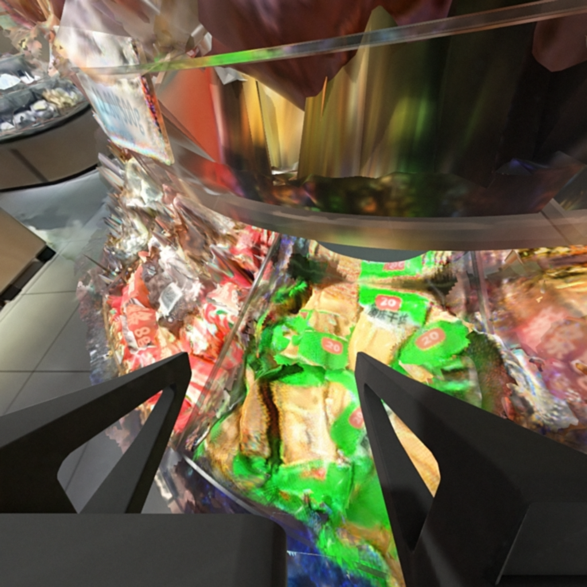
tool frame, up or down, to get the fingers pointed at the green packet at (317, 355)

down

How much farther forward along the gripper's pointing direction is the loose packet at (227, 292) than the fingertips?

about 14.0 cm

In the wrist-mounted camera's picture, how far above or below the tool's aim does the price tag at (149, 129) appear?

up 10.5 cm

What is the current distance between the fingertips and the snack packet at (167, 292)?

about 20.4 cm

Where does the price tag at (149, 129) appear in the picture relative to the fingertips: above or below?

above

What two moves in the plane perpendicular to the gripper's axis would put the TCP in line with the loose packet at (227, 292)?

left 6.0 cm, down 1.9 cm

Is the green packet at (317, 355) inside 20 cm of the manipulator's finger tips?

yep

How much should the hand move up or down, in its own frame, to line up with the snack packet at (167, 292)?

down 2.4 cm

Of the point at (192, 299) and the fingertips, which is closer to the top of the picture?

the point at (192, 299)

